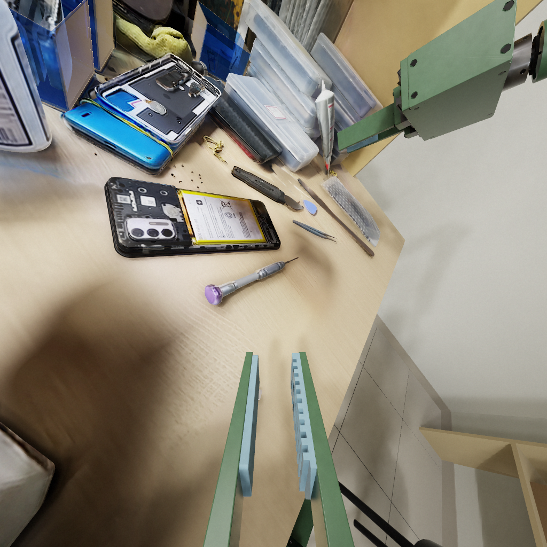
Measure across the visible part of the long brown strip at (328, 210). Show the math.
Actual span ≈ 21.3 cm
Endpoints: (297, 179), (374, 256)
Apparent span = √((374 − 297)² + (256 − 179)²) = 109 px
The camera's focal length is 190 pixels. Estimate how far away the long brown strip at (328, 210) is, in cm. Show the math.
Distance from the camera = focal length × actual span ÷ apparent span = 190 × 21.3 ÷ 109 = 37.1 cm
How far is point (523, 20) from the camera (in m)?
0.762
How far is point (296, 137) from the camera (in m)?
0.355
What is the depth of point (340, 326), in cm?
25.0
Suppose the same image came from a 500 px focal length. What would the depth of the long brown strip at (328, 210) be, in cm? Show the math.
Distance from the camera = focal length × actual span ÷ apparent span = 500 × 21.3 ÷ 109 = 97.7 cm
